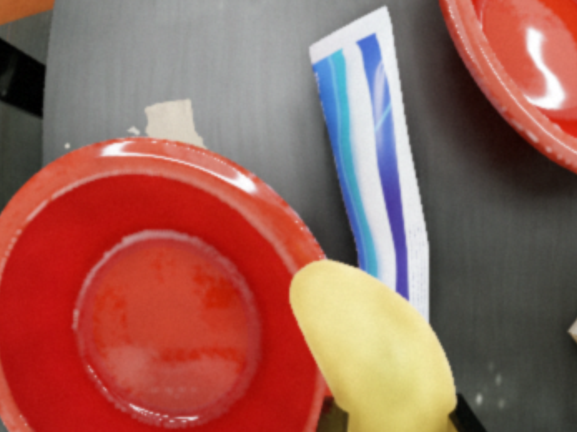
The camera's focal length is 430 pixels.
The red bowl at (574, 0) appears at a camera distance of twenty-one centimetres.
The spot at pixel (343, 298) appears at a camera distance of nine centimetres.
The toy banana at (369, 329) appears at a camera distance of eight centimetres.
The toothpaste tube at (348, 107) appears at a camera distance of eighteen centimetres.
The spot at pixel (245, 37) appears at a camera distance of twenty-one centimetres.
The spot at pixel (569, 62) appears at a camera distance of twenty-one centimetres.
